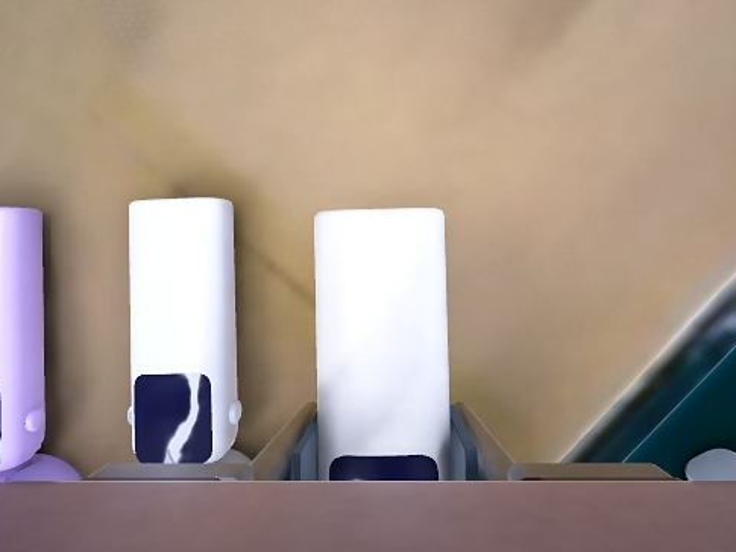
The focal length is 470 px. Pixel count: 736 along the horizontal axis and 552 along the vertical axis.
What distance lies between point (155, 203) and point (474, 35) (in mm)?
147

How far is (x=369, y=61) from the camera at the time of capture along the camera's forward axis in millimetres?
192

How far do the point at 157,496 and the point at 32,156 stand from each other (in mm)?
202

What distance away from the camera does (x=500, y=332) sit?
21.4cm

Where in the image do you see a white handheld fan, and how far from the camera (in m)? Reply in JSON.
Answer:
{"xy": [378, 372], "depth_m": 0.132}

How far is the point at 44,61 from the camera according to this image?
0.200 metres

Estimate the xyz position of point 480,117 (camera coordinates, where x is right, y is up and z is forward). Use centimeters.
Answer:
(4.9, 6.9, 19.4)

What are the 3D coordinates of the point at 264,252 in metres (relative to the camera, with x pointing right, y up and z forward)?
(-0.045, 0.012, 0.212)

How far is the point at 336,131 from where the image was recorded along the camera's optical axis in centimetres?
19.9

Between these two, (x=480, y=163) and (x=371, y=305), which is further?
(x=480, y=163)

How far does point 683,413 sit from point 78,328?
0.922 ft

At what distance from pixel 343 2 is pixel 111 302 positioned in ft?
0.549

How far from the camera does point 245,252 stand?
0.696ft

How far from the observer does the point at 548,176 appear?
0.198 m

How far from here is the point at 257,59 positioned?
194mm

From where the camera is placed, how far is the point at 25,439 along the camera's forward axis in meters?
0.203

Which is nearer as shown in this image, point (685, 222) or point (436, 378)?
point (436, 378)

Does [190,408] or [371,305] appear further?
[190,408]
